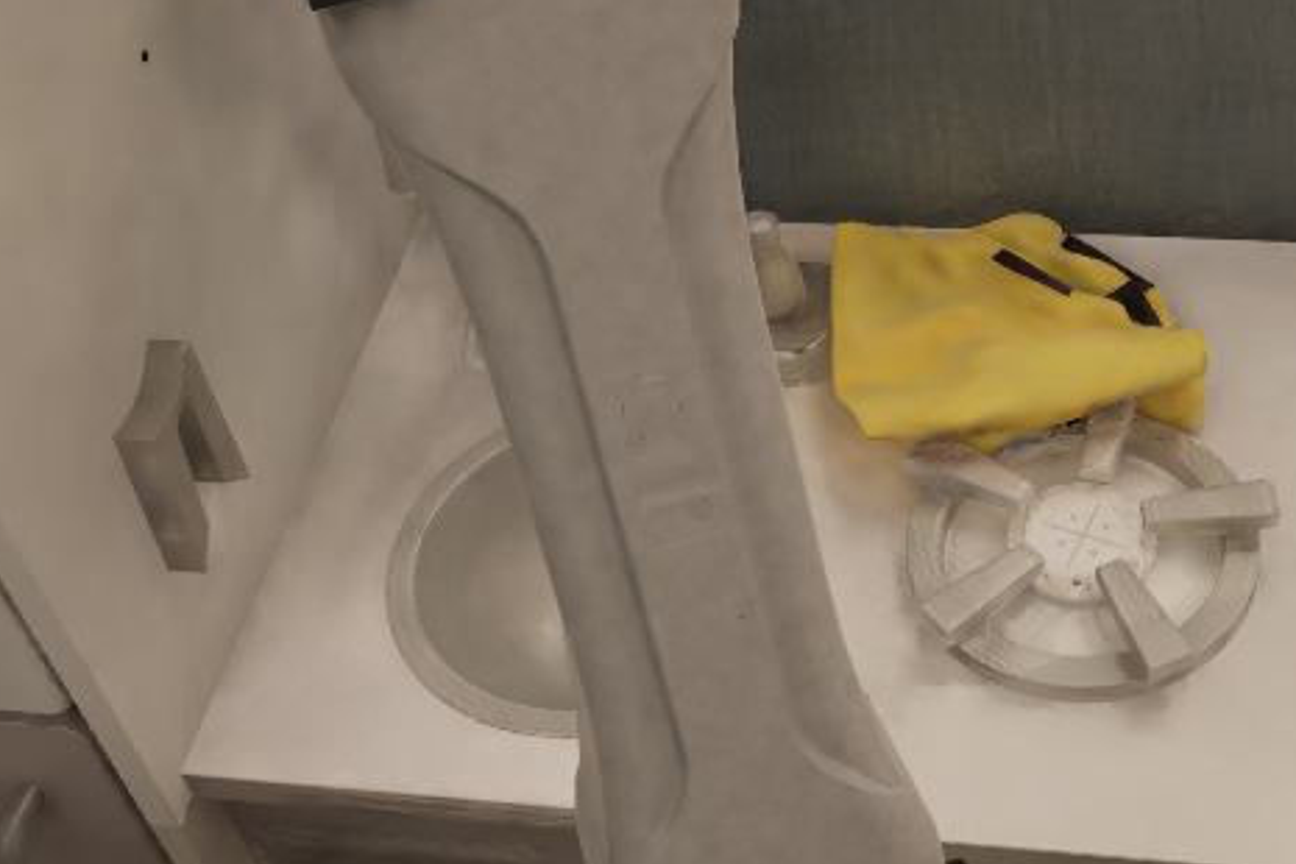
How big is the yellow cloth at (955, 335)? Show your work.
True size ≈ 13.7 cm
Edge pixels: (833, 343), (1176, 322)
Apparent size = √((1176 − 833)² + (343 − 322)²) = 344 px
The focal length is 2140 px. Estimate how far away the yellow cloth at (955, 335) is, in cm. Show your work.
Distance from the camera = focal length × true size ÷ apparent size = 2140 × 13.7 ÷ 344 = 85.2 cm
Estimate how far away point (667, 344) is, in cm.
35.1
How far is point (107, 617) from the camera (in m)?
0.70
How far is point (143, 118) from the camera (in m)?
0.70
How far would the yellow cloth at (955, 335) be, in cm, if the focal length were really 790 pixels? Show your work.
Distance from the camera = focal length × true size ÷ apparent size = 790 × 13.7 ÷ 344 = 31.5 cm
